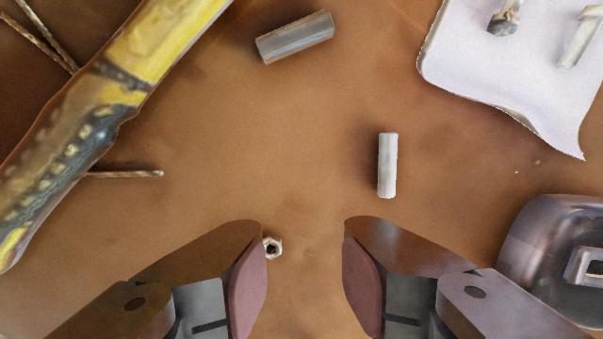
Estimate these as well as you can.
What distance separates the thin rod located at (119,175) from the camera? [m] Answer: Approx. 0.155 m.
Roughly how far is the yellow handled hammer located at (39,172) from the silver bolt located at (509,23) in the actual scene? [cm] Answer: Approx. 25.6 cm.
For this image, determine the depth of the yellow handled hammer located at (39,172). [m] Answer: Approx. 0.133 m.
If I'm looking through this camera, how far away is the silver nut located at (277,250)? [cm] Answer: Approx. 16.0 cm.
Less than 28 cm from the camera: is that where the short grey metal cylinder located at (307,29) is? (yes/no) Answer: Yes.
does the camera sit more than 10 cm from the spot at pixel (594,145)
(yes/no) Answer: Yes.
